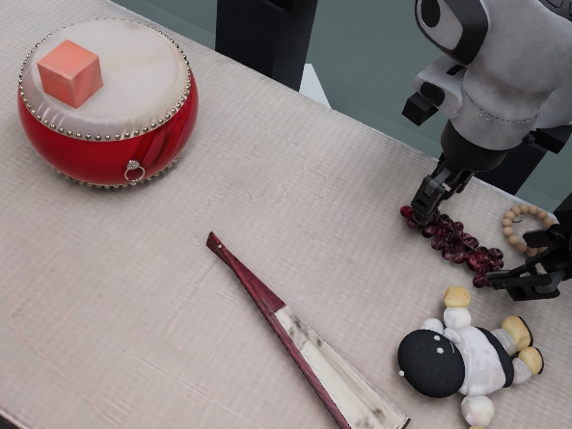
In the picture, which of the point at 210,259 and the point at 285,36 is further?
the point at 285,36

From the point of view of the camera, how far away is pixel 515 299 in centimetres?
71.5

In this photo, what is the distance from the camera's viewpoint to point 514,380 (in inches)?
29.00

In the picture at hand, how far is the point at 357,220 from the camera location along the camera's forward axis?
2.812 feet

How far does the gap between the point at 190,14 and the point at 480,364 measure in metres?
1.674

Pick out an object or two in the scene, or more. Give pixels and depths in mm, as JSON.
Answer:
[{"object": "drum", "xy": [146, 72], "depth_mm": 781}, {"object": "orange red block", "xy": [72, 77], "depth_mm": 695}, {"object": "wooden bead bracelet", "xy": [510, 239], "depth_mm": 858}]

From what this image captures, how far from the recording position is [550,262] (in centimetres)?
69.8

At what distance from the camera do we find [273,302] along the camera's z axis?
2.489ft

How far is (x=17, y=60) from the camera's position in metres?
0.940

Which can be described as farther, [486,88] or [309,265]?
[309,265]

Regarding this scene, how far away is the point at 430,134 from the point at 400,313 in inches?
47.06

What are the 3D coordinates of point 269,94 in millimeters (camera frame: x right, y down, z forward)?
(-26, -188, 967)

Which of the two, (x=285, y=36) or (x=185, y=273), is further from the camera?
(x=285, y=36)

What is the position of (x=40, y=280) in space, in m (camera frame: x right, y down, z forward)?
(-0.300, 0.080, 0.747)

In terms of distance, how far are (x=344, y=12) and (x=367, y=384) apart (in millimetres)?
1702

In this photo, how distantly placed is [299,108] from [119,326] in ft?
1.428

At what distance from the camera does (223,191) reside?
85.5cm

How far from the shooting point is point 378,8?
2.192 m
